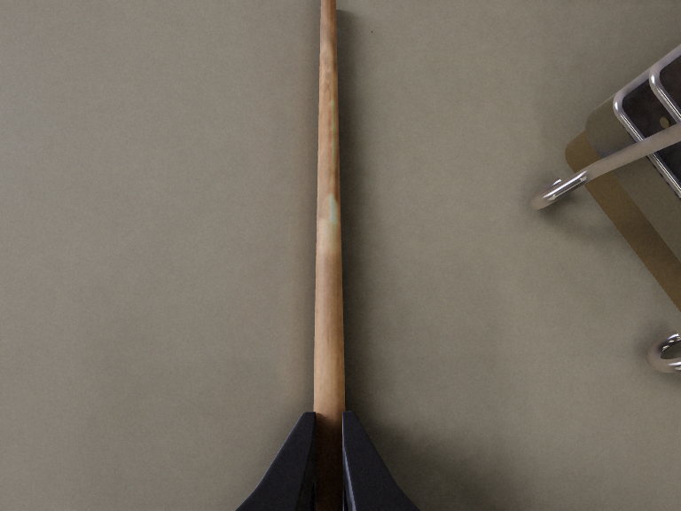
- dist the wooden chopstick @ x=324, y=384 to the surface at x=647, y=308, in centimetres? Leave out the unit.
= 9.9
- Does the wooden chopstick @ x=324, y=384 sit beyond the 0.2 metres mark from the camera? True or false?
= False.
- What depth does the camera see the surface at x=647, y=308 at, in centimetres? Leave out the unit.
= 12.8
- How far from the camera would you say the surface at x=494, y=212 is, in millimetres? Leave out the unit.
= 125
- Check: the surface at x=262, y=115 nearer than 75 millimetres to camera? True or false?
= False.
